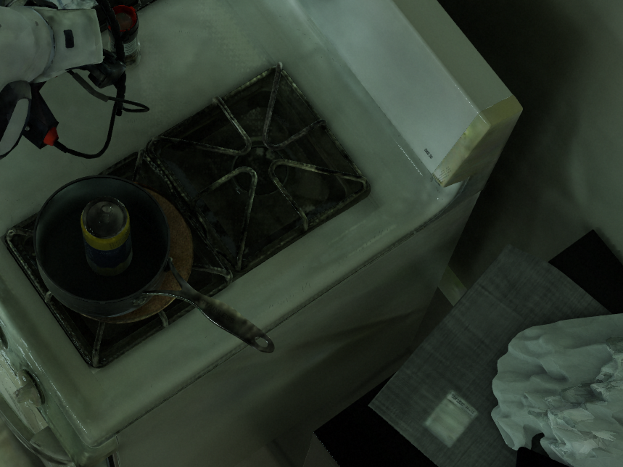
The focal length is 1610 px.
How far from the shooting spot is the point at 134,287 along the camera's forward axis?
2007 mm

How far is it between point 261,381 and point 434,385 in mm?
274

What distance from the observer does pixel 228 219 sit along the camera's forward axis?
6.959 ft

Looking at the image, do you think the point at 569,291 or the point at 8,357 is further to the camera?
the point at 569,291

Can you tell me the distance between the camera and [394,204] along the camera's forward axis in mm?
2120

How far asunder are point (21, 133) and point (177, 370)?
38.4cm

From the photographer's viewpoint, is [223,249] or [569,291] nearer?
[223,249]

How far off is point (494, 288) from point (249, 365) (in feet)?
1.198

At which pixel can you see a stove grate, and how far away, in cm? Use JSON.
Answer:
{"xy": [7, 238], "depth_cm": 205.4}

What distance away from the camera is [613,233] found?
2.294 metres

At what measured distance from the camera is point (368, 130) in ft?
7.049

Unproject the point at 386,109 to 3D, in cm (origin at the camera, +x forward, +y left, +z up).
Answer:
(201.0, -9.3, 15.5)

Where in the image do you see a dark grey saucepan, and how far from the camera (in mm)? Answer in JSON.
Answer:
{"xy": [60, 238], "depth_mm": 2019}

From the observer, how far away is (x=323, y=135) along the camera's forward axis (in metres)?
2.145

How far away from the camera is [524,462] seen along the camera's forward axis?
215.5 centimetres

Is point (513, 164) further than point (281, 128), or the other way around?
point (513, 164)

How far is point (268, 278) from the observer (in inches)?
81.84

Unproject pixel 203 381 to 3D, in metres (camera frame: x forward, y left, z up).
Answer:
(2.083, 0.139, -0.190)

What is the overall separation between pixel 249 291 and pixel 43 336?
26.6cm
